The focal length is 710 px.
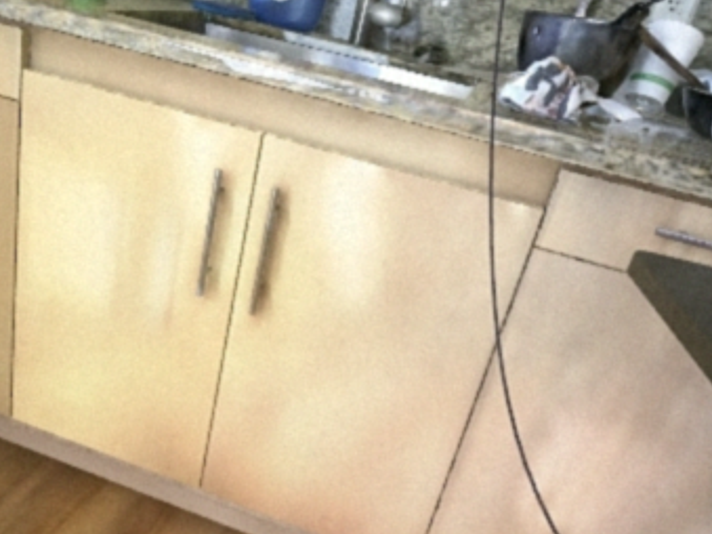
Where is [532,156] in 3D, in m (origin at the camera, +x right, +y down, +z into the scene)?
(0.221, -0.139, 0.941)

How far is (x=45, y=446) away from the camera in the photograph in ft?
4.496

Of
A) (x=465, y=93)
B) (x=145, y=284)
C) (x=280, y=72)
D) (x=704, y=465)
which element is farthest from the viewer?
(x=465, y=93)

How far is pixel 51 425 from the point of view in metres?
1.243

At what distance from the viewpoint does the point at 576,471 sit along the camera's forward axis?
1.044 m

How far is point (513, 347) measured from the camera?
3.299 ft

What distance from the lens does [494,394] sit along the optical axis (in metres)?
1.033

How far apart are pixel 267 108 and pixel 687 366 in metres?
0.657

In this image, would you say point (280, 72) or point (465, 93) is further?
point (465, 93)

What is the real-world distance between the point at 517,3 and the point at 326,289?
73.2 centimetres

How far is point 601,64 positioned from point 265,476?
828mm

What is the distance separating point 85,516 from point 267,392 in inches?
18.52

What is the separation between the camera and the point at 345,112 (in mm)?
973

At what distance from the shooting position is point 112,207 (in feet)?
3.522

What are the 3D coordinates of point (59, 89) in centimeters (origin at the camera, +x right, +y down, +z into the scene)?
(-44.1, -26.2, 103.1)

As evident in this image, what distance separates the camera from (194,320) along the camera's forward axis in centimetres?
110.5

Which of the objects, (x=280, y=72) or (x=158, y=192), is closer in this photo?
(x=280, y=72)
